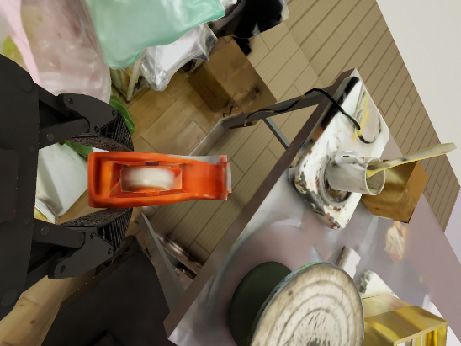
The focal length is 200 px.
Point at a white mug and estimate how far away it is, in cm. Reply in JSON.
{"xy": [347, 180], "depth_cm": 44.1}
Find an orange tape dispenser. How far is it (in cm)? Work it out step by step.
Pixel: (125, 173)
Endpoints: (87, 179), (231, 179)
Size in pixels = 231 - 87 = 144 px
Physical size ~ 13.0 cm
Depth = focal length * physical size / size in pixels = 200 * 13.0 / 144 = 18.1 cm
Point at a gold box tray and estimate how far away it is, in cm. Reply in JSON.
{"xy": [372, 309], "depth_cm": 50.1}
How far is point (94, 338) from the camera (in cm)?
74.0
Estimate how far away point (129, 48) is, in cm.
35.7
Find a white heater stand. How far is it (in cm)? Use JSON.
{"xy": [313, 160], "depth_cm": 46.2}
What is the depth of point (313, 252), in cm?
50.7
